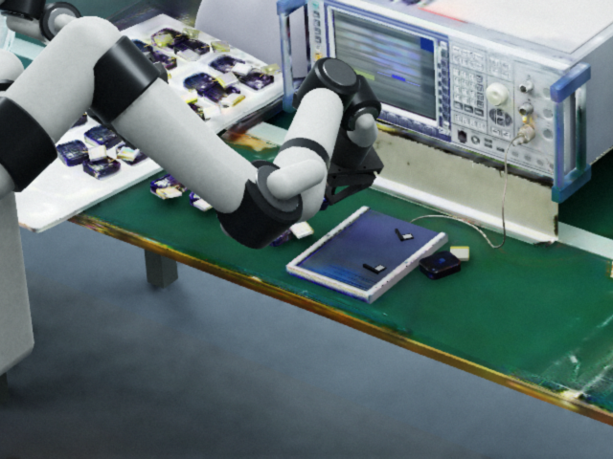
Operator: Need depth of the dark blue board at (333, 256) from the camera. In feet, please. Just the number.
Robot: 11.9
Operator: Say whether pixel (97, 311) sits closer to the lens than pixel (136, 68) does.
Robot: No
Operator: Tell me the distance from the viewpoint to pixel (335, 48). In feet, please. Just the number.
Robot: 12.2
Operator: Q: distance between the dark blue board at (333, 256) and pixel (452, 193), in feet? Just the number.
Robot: 0.7
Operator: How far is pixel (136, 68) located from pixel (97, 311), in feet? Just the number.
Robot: 6.1
